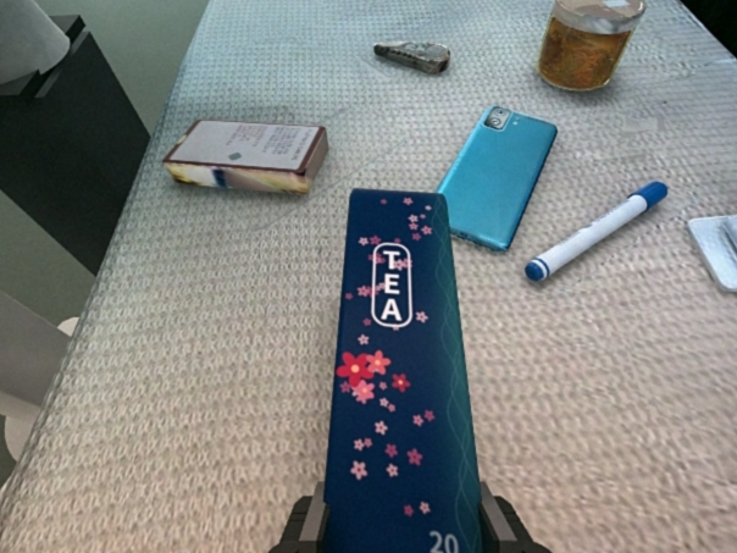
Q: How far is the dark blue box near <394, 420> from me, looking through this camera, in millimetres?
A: 147 mm or so.
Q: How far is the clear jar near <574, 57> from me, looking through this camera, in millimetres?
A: 371 mm or so.
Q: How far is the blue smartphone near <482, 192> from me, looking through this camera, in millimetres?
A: 311 mm or so.
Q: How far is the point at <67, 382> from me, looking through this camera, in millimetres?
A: 246 mm or so.
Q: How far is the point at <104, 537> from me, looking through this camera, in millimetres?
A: 200 mm or so.
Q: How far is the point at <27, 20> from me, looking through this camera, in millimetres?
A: 419 mm or so.
